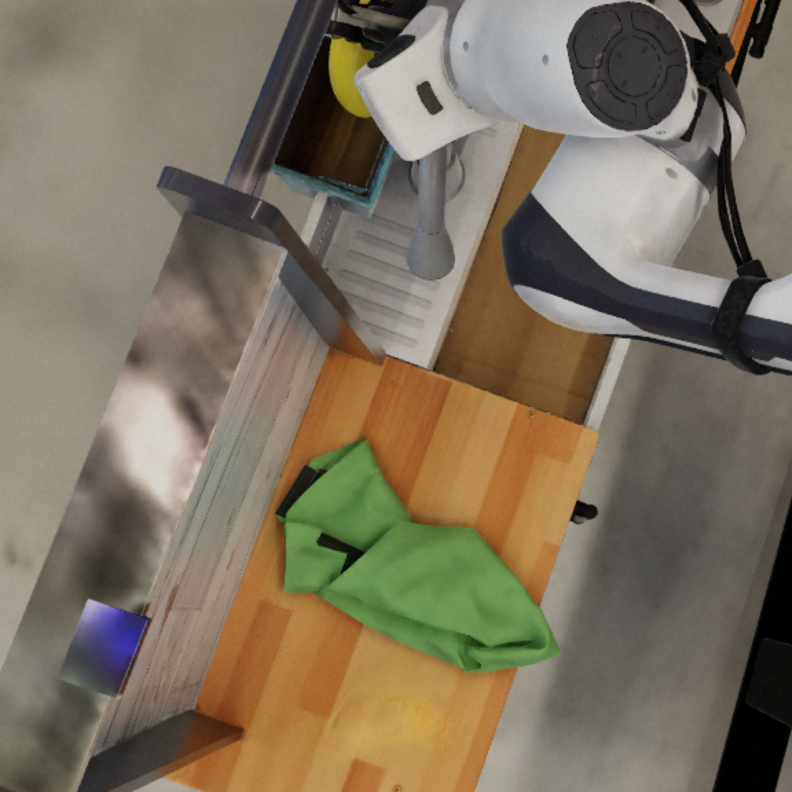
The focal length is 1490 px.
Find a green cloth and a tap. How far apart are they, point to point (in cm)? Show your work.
Green cloth: at (450, 590), depth ≈ 124.2 cm
Tap: at (425, 261), depth ≈ 115.3 cm
Offset in the image plane ≈ 26.6 cm
Depth offset = 124.2 - 115.3 = 8.9 cm
Straight-line distance = sqrt(offset in the image plane^2 + depth offset^2) = sqrt(26.6^2 + 8.9^2) = 28.0 cm
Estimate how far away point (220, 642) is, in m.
1.25
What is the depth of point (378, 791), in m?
1.25
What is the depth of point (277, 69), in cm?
80.2
